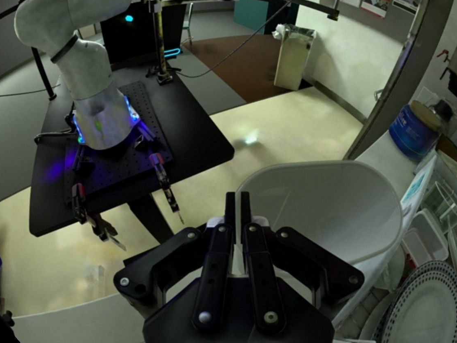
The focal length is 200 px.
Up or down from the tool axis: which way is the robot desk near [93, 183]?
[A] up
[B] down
B
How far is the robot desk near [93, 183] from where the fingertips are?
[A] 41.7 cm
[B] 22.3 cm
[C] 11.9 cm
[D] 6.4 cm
A
